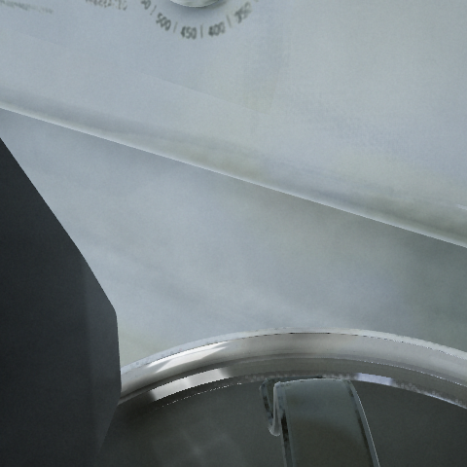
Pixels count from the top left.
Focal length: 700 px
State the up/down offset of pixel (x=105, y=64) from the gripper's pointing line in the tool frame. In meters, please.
0.022 m up.
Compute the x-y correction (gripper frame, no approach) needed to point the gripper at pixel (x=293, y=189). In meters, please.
0.006 m right and 0.020 m down.
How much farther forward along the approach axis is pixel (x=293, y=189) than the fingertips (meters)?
0.171 m.
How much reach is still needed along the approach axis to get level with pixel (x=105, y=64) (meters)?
0.220 m.
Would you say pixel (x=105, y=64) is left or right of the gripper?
Left.
